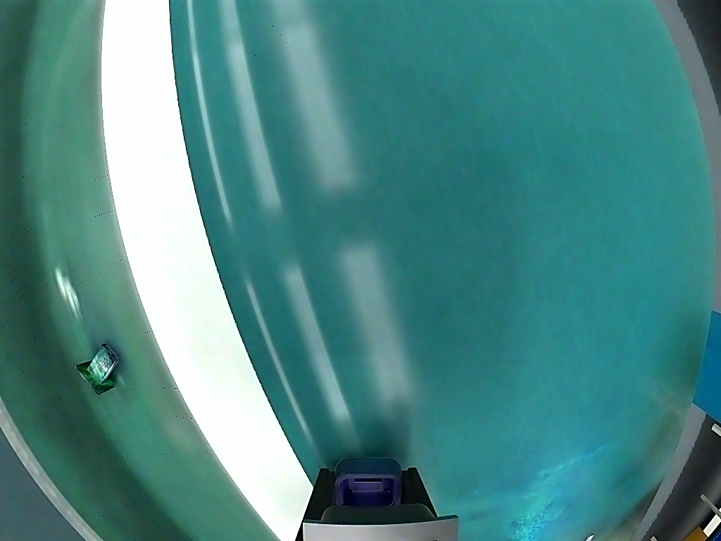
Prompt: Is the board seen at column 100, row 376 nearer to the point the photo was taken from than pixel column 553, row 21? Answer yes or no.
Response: No

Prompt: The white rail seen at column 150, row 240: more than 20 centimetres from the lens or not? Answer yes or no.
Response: No

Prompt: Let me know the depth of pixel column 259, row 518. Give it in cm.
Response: Roughly 16.1 centimetres

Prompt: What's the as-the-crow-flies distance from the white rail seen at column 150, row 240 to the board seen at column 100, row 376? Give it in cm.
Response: Roughly 9.3 centimetres

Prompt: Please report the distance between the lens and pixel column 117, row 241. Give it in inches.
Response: Roughly 5.0 inches

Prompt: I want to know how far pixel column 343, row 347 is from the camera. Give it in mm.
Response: Roughly 130 millimetres

